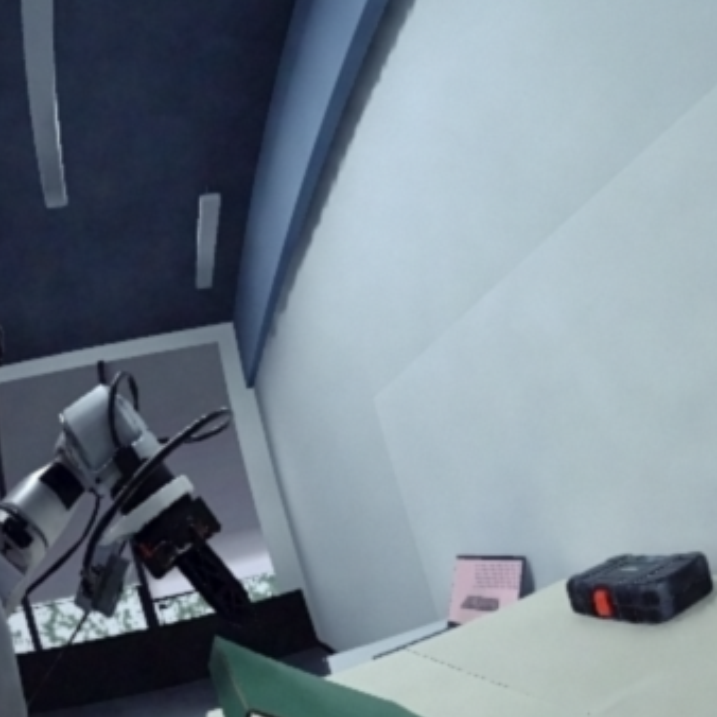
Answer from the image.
> At what distance from the camera does the black hard case at (639, 592) appear?
A) 109.9 cm
B) 64.0 cm
C) 188.6 cm
B) 64.0 cm
> Can you tell how far point (459, 113) is from the camera?
A) 39.3 cm
B) 70.0 cm
C) 124.6 cm
D) 222.1 cm
C) 124.6 cm
> Which is closer: point (486, 561), point (656, 569)?
A) point (486, 561)
B) point (656, 569)
B) point (656, 569)
> Work out which of point (418, 312) and point (544, 412) is closer to the camera.
A) point (418, 312)
B) point (544, 412)
B) point (544, 412)
> In terms of distance from the camera, does point (397, 238) exceed point (552, 107)?
A) Yes
B) No
A) Yes
> How far apart, point to point, are point (418, 312) and the black hard case at (639, 592)?
A) 112.5 cm
B) 443.0 cm
C) 56.7 cm
D) 223.3 cm
A) 112.5 cm
> Not the pixel distance, the real one: how far is point (459, 113) from point (544, 412)?
A) 43.0 cm
B) 75.6 cm
C) 233.5 cm
D) 132.9 cm
B) 75.6 cm
